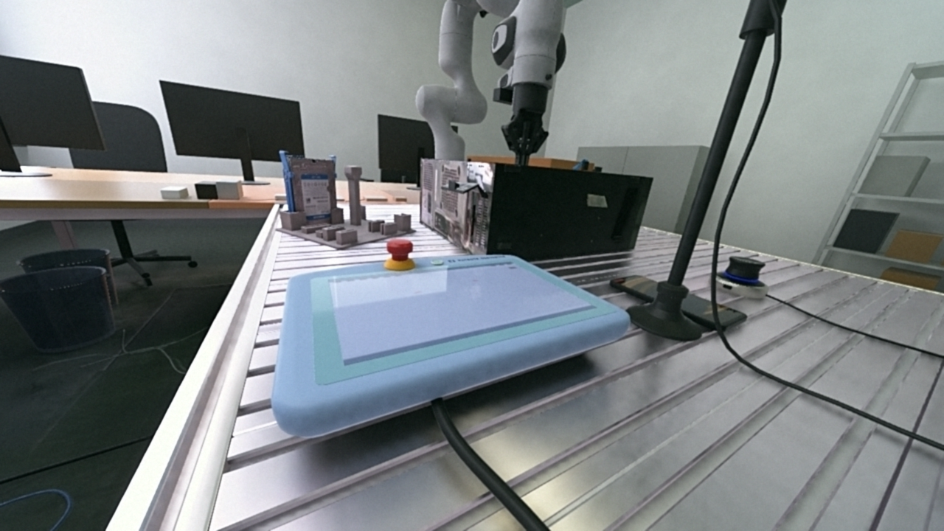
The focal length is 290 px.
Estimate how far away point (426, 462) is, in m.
0.179
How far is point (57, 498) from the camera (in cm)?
76.6
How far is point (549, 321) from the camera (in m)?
0.247
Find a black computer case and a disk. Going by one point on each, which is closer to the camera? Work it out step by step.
Black computer case: pixel (538, 194), depth ≈ 52.6 cm
Disk: pixel (313, 182), depth ≈ 63.5 cm
Compare the depths: 52.6 < 63.5
Closer to the camera: black computer case
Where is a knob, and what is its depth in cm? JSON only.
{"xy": [734, 276], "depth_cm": 49.0}
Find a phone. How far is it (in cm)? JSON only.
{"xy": [648, 288], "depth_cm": 44.7}
